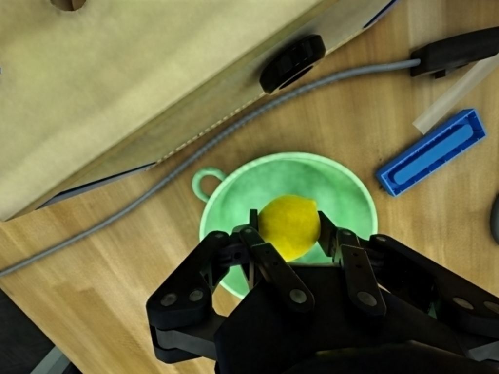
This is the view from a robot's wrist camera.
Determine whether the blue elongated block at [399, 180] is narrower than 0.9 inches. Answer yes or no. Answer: no
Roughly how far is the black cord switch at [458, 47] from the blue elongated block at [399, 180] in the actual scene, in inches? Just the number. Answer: 4.5
